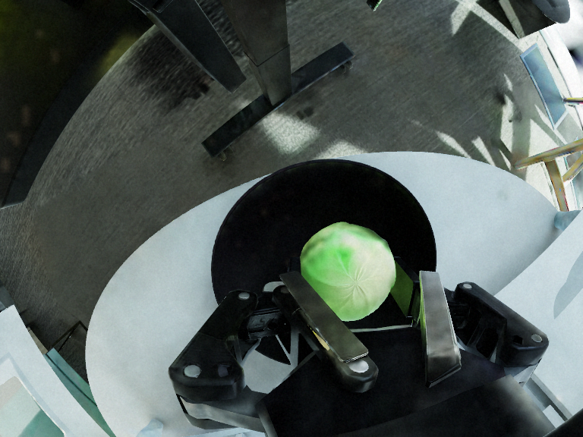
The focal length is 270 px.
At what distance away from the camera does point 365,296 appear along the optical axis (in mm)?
130

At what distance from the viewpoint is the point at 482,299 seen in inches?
3.79

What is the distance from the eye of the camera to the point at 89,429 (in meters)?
0.210

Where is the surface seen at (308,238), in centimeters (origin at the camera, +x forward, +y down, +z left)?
(23.1, 1.8, -1.5)

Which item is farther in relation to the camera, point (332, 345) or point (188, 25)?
point (188, 25)

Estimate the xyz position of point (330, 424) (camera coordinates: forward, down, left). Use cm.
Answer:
(5.2, 5.1, -1.0)

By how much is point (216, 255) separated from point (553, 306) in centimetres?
25.6

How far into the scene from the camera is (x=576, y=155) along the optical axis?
0.883 meters

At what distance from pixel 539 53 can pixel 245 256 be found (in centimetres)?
174.8

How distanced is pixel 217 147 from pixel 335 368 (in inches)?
33.59

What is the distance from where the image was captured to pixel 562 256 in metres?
0.148

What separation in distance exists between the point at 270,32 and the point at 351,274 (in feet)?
1.292

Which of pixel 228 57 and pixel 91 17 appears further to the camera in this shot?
pixel 228 57

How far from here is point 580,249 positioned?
0.134 m

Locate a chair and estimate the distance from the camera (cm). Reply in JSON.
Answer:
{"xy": [576, 146], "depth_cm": 59.5}

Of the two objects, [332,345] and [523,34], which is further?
[523,34]

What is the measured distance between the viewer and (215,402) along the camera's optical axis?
0.064 meters

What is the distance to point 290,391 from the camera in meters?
0.064
